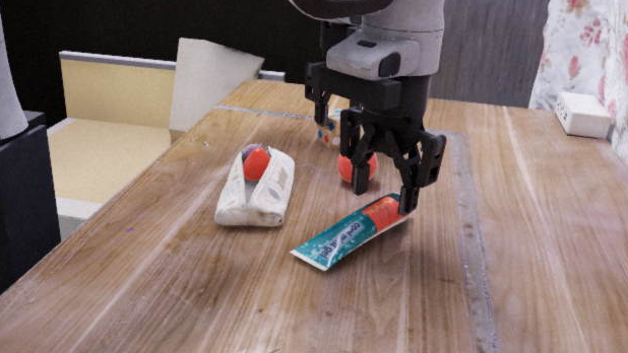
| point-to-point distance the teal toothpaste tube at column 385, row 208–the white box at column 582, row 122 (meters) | 0.572 |
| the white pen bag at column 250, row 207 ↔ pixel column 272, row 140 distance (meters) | 0.303 |
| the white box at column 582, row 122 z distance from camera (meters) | 1.121 |
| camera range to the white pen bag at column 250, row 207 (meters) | 0.744 |
